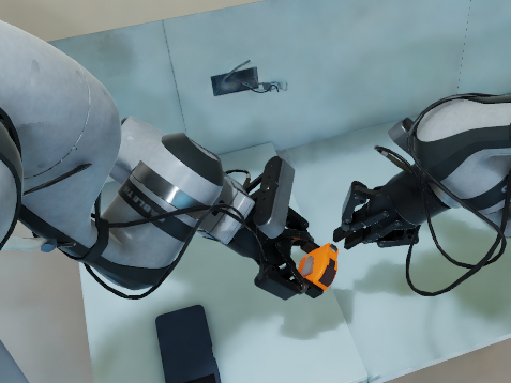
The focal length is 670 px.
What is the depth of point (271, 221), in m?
0.820
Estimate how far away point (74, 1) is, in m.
0.736
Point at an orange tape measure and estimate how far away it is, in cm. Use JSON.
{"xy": [315, 270], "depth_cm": 95.3}
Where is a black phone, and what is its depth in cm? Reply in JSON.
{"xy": [178, 330], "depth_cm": 107.4}
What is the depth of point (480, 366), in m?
1.241
